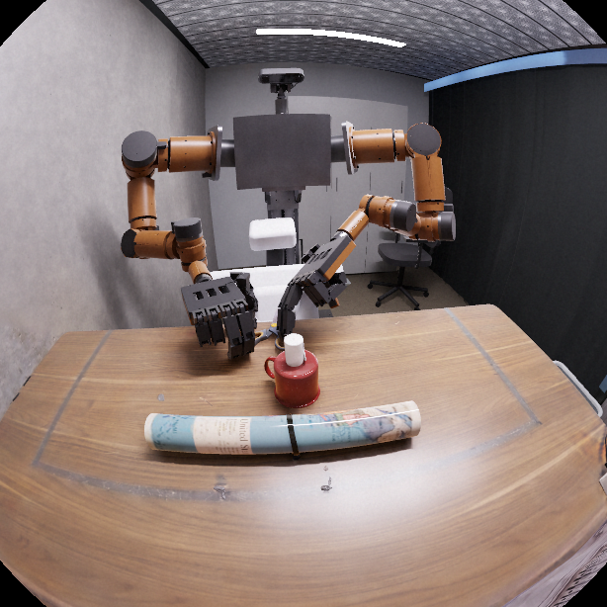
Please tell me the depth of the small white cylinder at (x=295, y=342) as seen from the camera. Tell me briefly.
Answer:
Looks like 45.4 centimetres.
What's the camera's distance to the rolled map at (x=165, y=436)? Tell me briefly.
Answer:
Looks like 36.3 centimetres.
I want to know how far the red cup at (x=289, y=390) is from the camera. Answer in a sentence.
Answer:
Its depth is about 46.8 centimetres.
